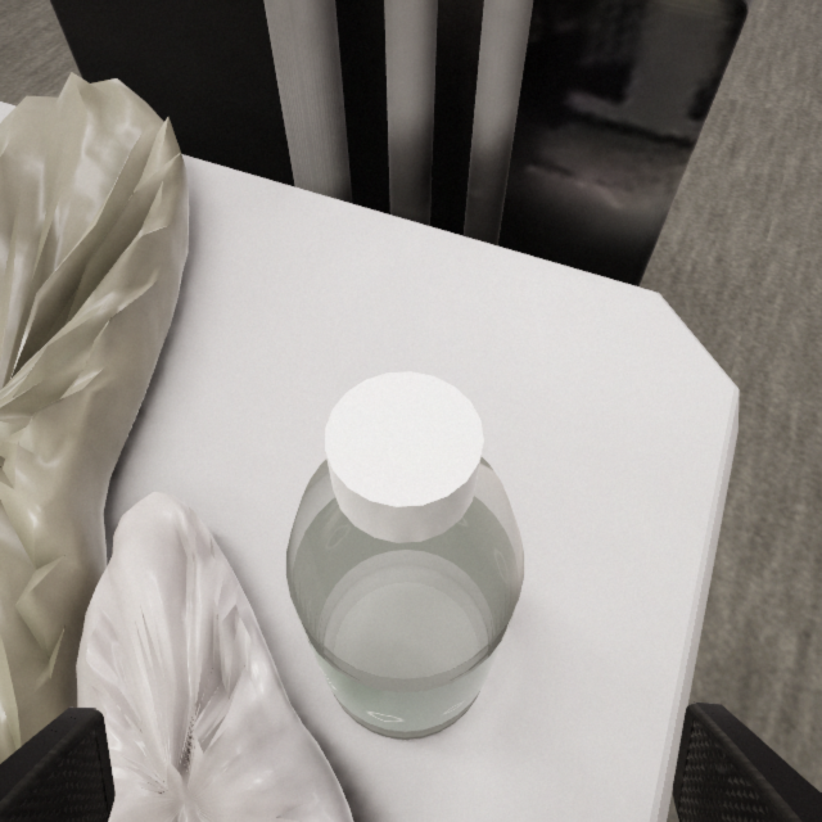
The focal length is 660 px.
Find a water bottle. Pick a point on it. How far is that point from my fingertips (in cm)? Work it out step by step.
Where the fingertips would meet: pixel (394, 747), depth ≈ 11.7 cm
Water bottle: pixel (429, 506), depth ≈ 11.8 cm
Forward = object depth - fingertip depth = 11.8 - 11.7 = 0.1 cm
Right of the fingertips ≈ 0.6 cm
Down from the fingertips ≈ -4.2 cm
Straight-line distance = √(forward² + right² + down²) = √(0.1² + 0.6² + (-4.2)²) = 4.2 cm
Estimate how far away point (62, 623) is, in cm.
22.0
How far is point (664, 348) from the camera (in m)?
0.341
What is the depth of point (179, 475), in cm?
29.9
